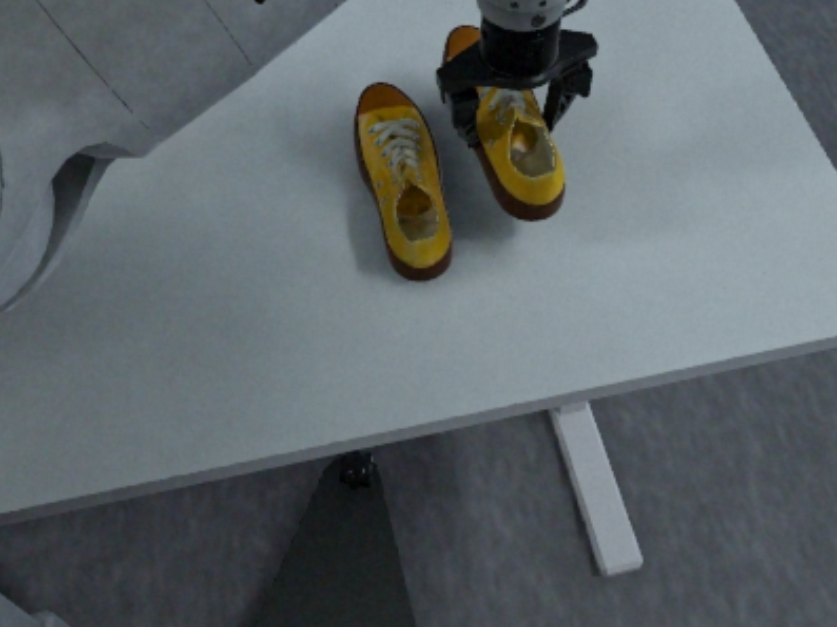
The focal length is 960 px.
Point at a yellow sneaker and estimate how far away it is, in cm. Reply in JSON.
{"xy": [388, 169], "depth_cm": 94.3}
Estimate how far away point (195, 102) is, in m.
0.386
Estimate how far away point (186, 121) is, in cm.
39.6
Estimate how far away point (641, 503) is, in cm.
159.7
